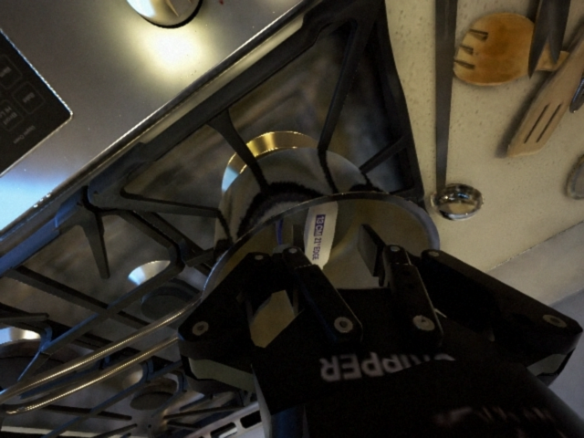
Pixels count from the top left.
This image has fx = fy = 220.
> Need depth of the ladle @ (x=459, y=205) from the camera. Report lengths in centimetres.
32.3
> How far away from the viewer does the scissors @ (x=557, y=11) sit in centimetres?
21.6
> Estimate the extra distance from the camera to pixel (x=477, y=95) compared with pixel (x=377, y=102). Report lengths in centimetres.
4.3
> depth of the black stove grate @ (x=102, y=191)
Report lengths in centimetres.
18.4
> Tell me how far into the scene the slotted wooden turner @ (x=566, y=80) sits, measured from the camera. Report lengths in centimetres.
25.7
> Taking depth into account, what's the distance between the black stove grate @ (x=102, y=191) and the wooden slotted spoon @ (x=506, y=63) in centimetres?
41.5
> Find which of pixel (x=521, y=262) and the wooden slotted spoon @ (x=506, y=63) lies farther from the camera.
pixel (x=521, y=262)
